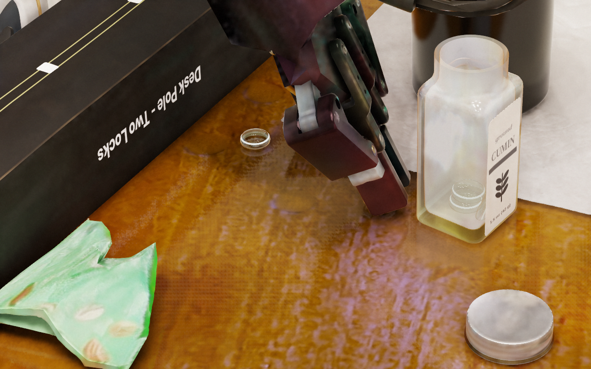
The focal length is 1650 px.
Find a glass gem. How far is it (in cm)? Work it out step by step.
Position in the image: (256, 139)
Edge pixels: (240, 138), (270, 138)
Apparent span = 270 - 240 = 30 px
Physical span: about 1.7 cm
Distance from the camera = focal length * physical span / apparent span = 1650 * 1.7 / 30 = 93.5 cm
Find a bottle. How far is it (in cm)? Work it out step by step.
Position in the image: (476, 118)
Edge pixels: (462, 240), (473, 34)
Apparent span = sqrt((473 - 462)^2 + (240 - 34)^2) = 206 px
Physical span: about 10.8 cm
Distance from the camera = focal length * physical span / apparent span = 1650 * 10.8 / 206 = 86.5 cm
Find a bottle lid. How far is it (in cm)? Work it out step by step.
Position in the image: (523, 321)
Edge pixels: (465, 327), (553, 327)
Apparent span = 553 - 465 = 88 px
Physical span: about 4.2 cm
Distance from the camera = focal length * physical span / apparent span = 1650 * 4.2 / 88 = 78.8 cm
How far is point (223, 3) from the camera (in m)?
0.809
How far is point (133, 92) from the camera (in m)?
0.906
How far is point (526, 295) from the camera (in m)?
0.815
